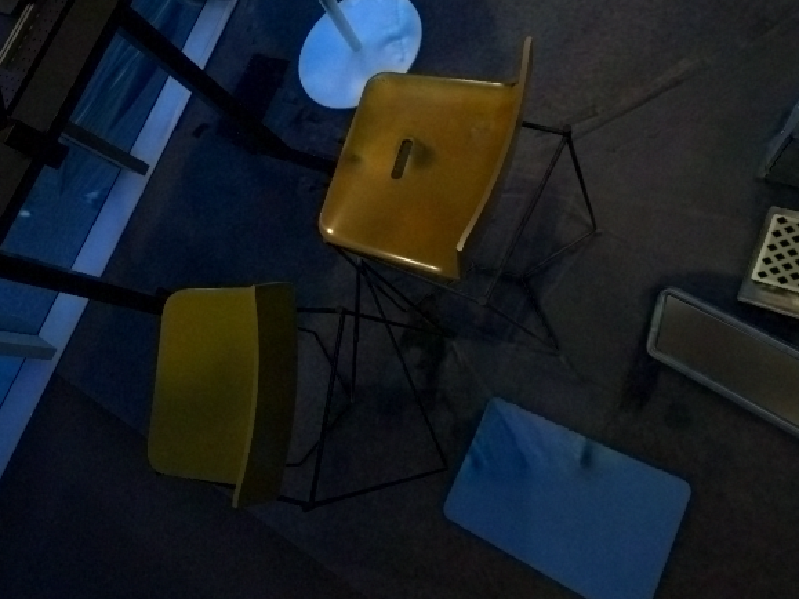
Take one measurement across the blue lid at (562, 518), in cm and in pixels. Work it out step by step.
Real size ≈ 39.4 cm
Opposite edges: (540, 571), (597, 441)
Apparent size = √((597 - 540)² + (571 - 441)²) = 142 px
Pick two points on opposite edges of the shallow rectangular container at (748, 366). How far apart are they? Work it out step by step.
Real size ≈ 21.1 cm
Opposite edges: (730, 400), (768, 332)
Apparent size = √((768 - 730)² + (400 - 332)²) = 78 px
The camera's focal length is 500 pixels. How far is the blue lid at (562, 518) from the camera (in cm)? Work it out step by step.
Distance from the camera = focal length · real size / apparent size = 500 · 39.4 / 142 = 138.7 cm
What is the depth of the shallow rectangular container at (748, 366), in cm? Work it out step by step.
Distance from the camera = focal length · real size / apparent size = 500 · 21.1 / 78 = 135.3 cm
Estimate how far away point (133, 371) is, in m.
2.181
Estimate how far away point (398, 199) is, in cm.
109.8
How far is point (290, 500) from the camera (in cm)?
102.2
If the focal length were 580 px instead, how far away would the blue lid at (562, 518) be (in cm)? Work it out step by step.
Distance from the camera = focal length · real size / apparent size = 580 · 39.4 / 142 = 160.9 cm
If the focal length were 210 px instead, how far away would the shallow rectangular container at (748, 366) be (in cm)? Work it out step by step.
Distance from the camera = focal length · real size / apparent size = 210 · 21.1 / 78 = 56.8 cm
